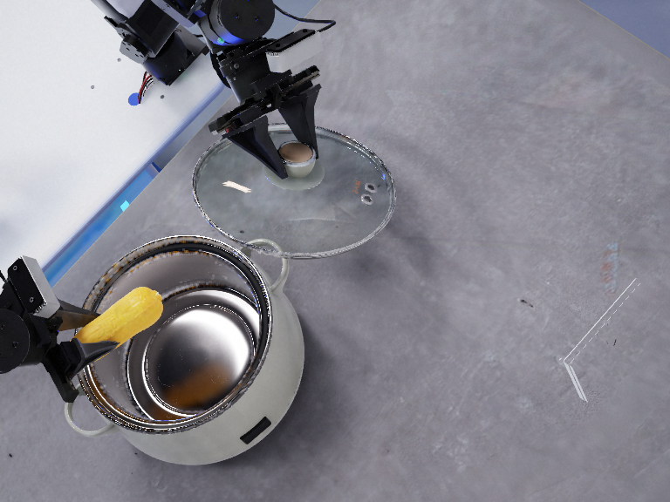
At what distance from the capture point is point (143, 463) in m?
1.92

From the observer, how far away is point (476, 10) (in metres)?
2.04

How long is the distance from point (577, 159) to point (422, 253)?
0.21m

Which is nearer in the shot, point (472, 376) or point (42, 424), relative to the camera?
point (472, 376)

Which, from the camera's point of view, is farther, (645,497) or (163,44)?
(163,44)

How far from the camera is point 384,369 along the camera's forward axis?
6.171 feet

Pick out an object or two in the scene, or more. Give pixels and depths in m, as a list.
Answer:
- yellow vegetable [126, 315]: 1.778 m

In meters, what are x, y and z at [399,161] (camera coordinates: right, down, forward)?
(0.079, -0.108, 1.985)

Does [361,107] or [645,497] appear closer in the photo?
[645,497]

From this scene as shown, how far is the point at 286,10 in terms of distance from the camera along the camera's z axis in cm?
305.6

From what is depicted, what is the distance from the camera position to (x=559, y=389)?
181.3 cm

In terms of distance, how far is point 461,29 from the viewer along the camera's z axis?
2.04 metres

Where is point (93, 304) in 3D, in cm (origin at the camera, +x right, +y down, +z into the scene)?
(-27.6, 6.1, 187.5)

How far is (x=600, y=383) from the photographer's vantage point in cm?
180.2

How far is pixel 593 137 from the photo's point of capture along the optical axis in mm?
1925

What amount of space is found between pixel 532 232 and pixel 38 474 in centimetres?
65.2

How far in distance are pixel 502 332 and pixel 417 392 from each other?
11.8cm

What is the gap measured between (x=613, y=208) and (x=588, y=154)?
78 millimetres
